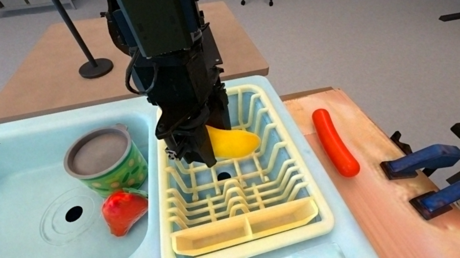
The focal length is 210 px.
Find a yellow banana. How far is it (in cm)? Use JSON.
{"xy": [225, 149], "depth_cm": 18.8}
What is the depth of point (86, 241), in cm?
21.0
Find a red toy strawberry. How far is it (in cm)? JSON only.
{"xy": [131, 207], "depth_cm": 19.2}
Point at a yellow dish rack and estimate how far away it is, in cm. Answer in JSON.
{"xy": [192, 243], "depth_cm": 18.1}
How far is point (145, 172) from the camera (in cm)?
24.9
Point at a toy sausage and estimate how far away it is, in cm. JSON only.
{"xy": [347, 169], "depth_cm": 25.0}
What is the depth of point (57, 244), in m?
0.210
